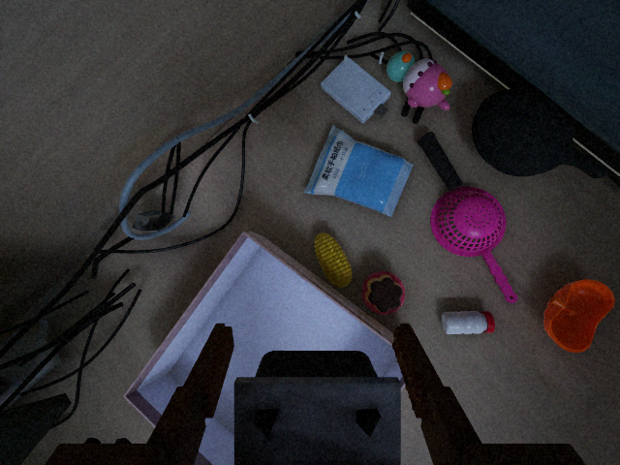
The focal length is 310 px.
is the blue tissue pack at (368, 182) further away than 0.7 metres from cam
a. No
b. Yes
a

Who's farther from the camera here, the small white box at (342, 83) or the orange plastic toy at (577, 325)?
a. the orange plastic toy
b. the small white box
b

I'd like the distance from the camera to the pink toy strainer at (485, 253).
a. 0.094 metres
b. 0.322 metres
c. 0.214 metres
d. 0.142 metres
b

